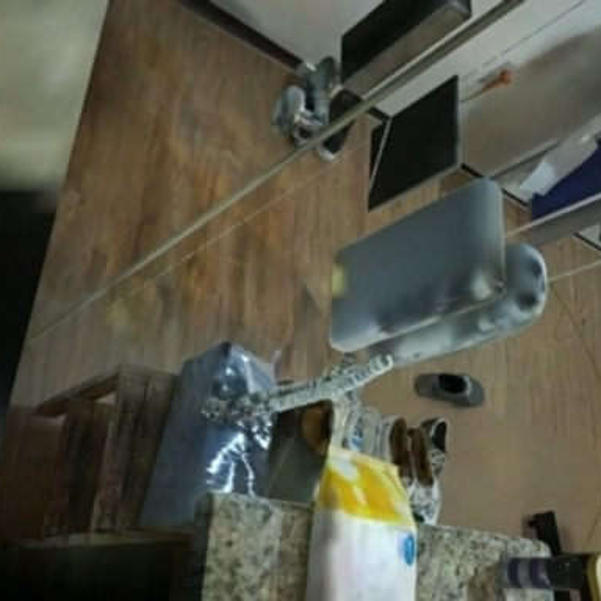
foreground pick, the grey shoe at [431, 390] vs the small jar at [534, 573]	the small jar
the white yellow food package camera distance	80.8 cm
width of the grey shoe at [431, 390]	11.0 cm
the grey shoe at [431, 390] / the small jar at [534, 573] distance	123.0 cm
